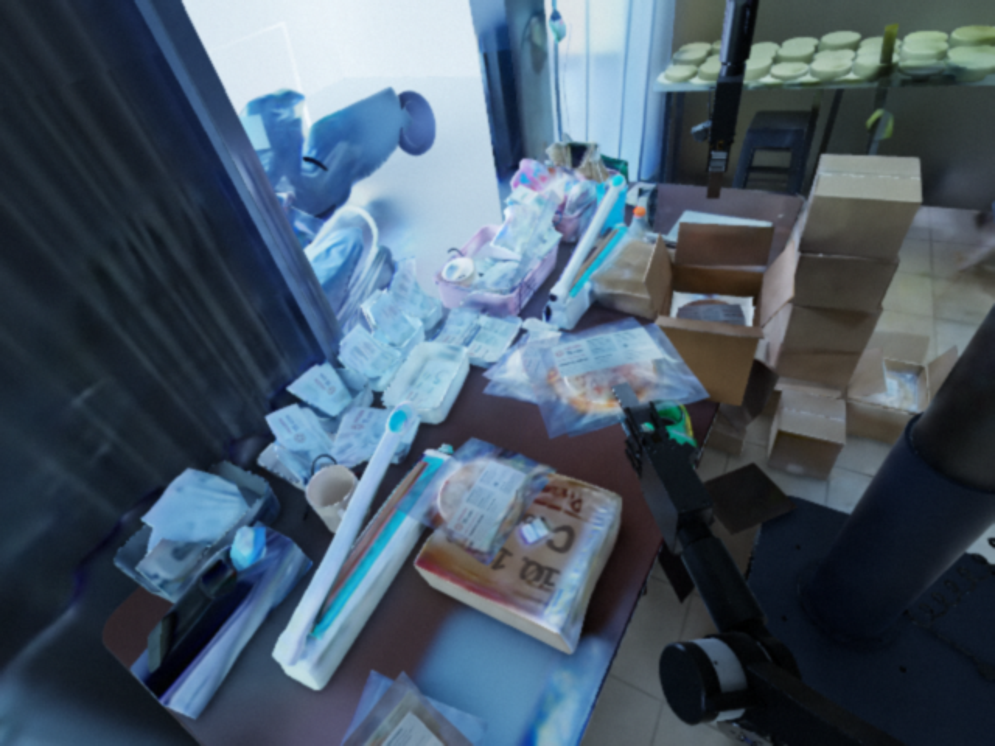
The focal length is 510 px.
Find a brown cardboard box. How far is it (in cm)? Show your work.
Pixel: (731, 247)
Opposite edges: (713, 400), (722, 223)
Size in pixels = sqrt((722 - 713)**2 + (400 - 223)**2) = 177 px
Actual size ~ 34.3 cm
Distance from the camera = focal length * actual size / size in pixels = 510 * 34.3 / 177 = 98.8 cm
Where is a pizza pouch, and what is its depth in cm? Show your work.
Pixel: (557, 381)
Opposite edges: (533, 391), (663, 355)
Size in pixels = sqrt((663 - 533)**2 + (391 - 355)**2) = 135 px
Actual size ~ 19.6 cm
Distance from the camera = focal length * actual size / size in pixels = 510 * 19.6 / 135 = 74.0 cm
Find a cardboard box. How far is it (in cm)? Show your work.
Pixel: (821, 428)
Opposite edges: (800, 475), (815, 394)
Size in pixels = sqrt((815 - 800)**2 + (475 - 394)**2) = 82 px
Actual size ~ 26.8 cm
Distance from the camera = focal length * actual size / size in pixels = 510 * 26.8 / 82 = 166.7 cm
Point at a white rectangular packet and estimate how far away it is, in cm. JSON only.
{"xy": [350, 425], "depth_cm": 107.1}
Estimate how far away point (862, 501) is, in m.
0.922
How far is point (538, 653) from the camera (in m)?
0.750
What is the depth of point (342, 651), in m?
0.781
